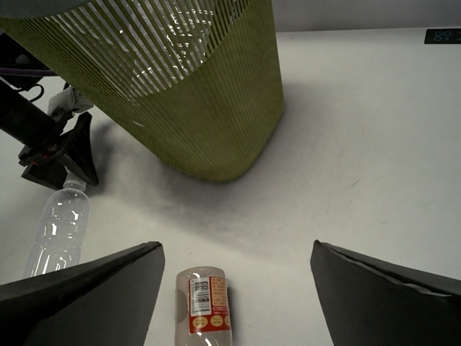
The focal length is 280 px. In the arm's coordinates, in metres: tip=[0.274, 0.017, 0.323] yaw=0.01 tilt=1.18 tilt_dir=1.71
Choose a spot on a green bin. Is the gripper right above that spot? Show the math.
Green bin: pixel (207, 140)
Going straight down, the gripper lands at: (303, 303)
Error right in the image ≈ -0.075 m
Error up in the image ≈ 0.161 m
Image right, in the arm's axes = (cos(yaw), sin(yaw)) = (cos(0.01), sin(0.01)) = (1.000, 0.010)
Image up, in the arm's axes = (-sin(yaw), cos(yaw)) = (-0.010, 1.000)
Move = error right · image right + error up · image up = -0.075 · (1.000, 0.010) + 0.161 · (-0.010, 1.000) = (-0.077, 0.160) m
Goal = tip + move = (0.274, 0.017) + (-0.077, 0.160) = (0.197, 0.177) m
Length of the move = √((-0.077)² + 0.160²) = 0.178 m
Lined up (within 0.02 m)? 0.178 ≥ 0.02, so no
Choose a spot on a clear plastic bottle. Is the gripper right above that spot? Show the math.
Clear plastic bottle: pixel (46, 257)
Going straight down, the gripper lands at: (303, 303)
Error right in the image ≈ -0.321 m
Error up in the image ≈ 0.060 m
Image right, in the arm's axes = (cos(yaw), sin(yaw)) = (cos(0.01), sin(0.01)) = (1.000, 0.010)
Image up, in the arm's axes = (-sin(yaw), cos(yaw)) = (-0.010, 1.000)
Move = error right · image right + error up · image up = -0.321 · (1.000, 0.010) + 0.060 · (-0.010, 1.000) = (-0.322, 0.057) m
Goal = tip + move = (0.274, 0.017) + (-0.322, 0.057) = (-0.048, 0.074) m
Length of the move = √((-0.322)² + 0.057²) = 0.327 m
Lined up (within 0.02 m)? 0.327 ≥ 0.02, so no
